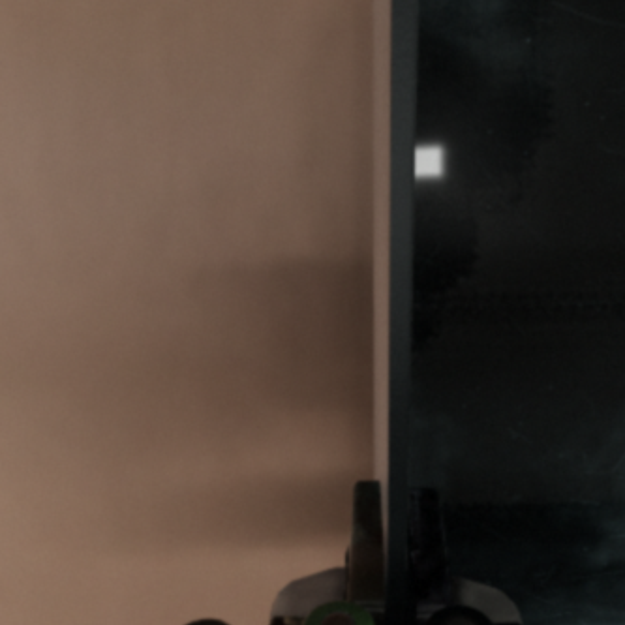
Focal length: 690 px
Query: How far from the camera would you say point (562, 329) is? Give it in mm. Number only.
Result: 194
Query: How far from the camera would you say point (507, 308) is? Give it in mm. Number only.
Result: 192
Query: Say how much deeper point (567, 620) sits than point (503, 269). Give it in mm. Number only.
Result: 50
